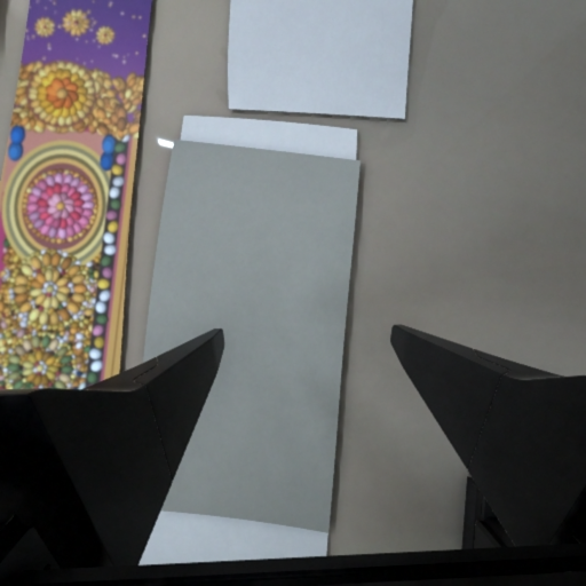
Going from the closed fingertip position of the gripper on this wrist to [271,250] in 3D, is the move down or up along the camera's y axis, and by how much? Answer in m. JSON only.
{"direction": "up", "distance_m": 0.053}

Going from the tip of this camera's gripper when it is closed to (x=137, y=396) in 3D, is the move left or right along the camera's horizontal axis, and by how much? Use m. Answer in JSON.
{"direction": "left", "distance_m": 0.047}

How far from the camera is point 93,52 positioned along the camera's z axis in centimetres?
15.6

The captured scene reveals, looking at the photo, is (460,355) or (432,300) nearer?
(460,355)

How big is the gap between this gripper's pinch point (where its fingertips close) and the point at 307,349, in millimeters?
44

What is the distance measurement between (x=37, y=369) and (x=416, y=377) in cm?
24.1

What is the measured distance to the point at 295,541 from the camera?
149 millimetres

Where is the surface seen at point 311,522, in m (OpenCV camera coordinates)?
(0.013, 0.158, 0.147)

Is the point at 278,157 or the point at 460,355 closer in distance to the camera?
the point at 460,355

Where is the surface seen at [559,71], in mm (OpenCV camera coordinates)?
(201, -168, 161)

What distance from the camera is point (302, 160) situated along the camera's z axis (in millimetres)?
153

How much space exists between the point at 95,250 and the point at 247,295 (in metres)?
0.114

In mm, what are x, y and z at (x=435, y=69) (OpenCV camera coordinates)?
(107, -168, 160)

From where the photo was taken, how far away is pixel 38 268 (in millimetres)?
151

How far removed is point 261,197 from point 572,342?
251 mm

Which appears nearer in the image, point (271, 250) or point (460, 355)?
point (460, 355)

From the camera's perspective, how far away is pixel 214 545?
14.8cm

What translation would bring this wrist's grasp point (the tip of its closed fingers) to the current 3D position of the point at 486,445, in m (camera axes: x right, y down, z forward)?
(0.050, 0.023, -0.047)

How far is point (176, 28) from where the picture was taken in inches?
6.25

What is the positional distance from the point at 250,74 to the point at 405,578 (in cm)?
24.3

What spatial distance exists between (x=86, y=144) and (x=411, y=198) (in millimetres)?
240

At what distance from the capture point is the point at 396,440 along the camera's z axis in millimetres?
153

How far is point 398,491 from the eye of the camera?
152 millimetres

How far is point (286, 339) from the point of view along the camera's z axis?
150mm

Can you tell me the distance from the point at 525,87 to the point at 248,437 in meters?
0.329
